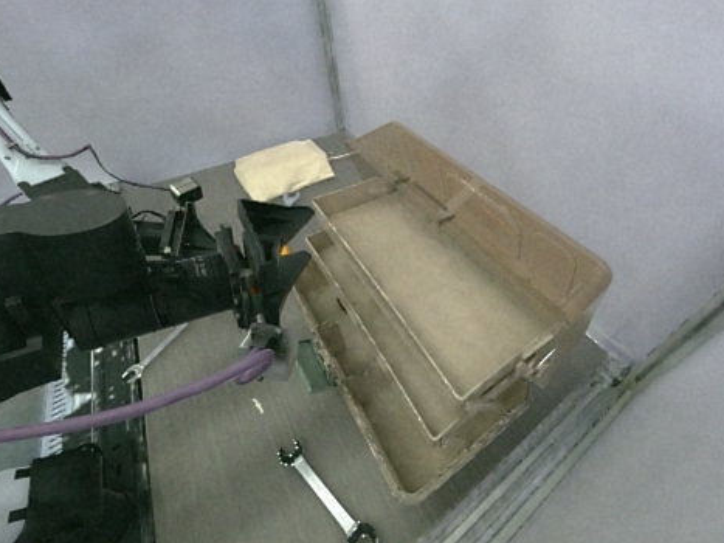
Let me check the distance from the beige cloth bag located at (264, 185) to the brown toolbox located at (470, 343). Give it in mm.
=> In the real scene, the beige cloth bag located at (264, 185) and the brown toolbox located at (470, 343) are separated by 810 mm, point to point.
Tell me how far it is between the silver wrench located at (295, 458) and the surface at (405, 262). Give it in mm.
=> The vector from the silver wrench located at (295, 458) to the surface at (405, 262) has a length of 324 mm.
I'd like the distance from the camera to the silver wrench located at (295, 458). Give it in mm.
=> The distance from the camera to the silver wrench located at (295, 458) is 526 mm.
Which object lies further away from the lens, the beige cloth bag located at (264, 185) or the brown toolbox located at (470, 343)?
=> When the beige cloth bag located at (264, 185) and the brown toolbox located at (470, 343) are compared by camera distance, the farther is the beige cloth bag.
If you measured from the camera, would the surface at (123, 359) or the surface at (405, 262) be closer?
=> Between the surface at (405, 262) and the surface at (123, 359), the nearer to the camera turns out to be the surface at (405, 262).
How far does the camera sit from the surface at (185, 484) in mm?
=> The surface at (185, 484) is at a depth of 537 mm.
How far away from the viewer does the surface at (636, 380) sit in mm?
=> The surface at (636, 380) lies at roughly 542 mm from the camera.
Seen from the camera, which is farther off, the surface at (155, 349) or the surface at (141, 525)?
=> Of the two, the surface at (155, 349) and the surface at (141, 525), the farther is the surface at (155, 349).
